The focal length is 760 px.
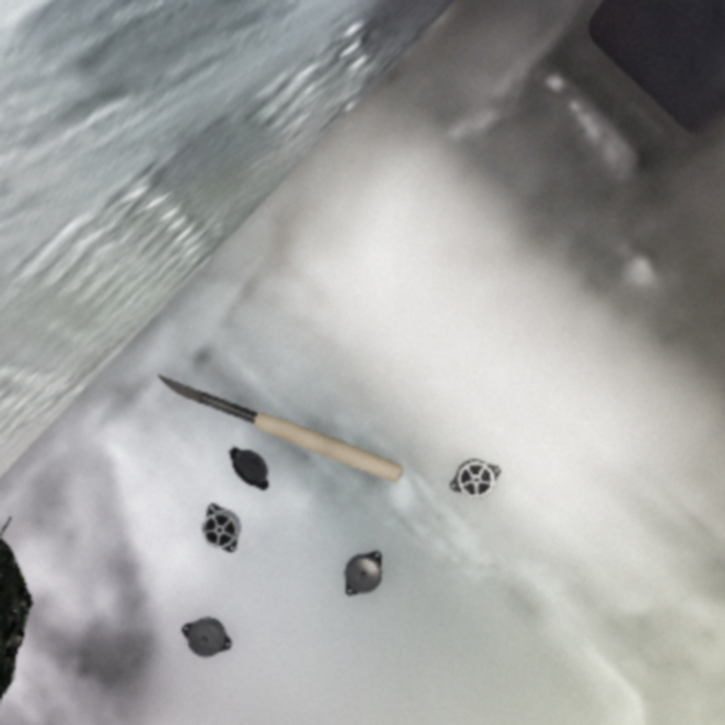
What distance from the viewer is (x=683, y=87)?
1.168ft

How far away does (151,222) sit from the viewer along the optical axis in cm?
31.0

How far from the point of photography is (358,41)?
329 mm

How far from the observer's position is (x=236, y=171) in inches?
13.20

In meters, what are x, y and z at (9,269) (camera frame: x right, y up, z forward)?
(-0.118, 0.032, 0.255)

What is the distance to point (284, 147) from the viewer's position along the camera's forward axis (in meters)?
0.357

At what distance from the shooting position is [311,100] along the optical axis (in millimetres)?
340

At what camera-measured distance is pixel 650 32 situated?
13.66 inches

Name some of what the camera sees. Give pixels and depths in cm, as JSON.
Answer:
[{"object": "small beige handled knife", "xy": [382, 466], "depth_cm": 37.7}]

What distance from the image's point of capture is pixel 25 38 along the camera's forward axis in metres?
0.182

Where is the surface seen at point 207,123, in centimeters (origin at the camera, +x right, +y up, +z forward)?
(-5.8, 9.0, 28.2)

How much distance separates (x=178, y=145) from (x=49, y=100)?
2.94 inches
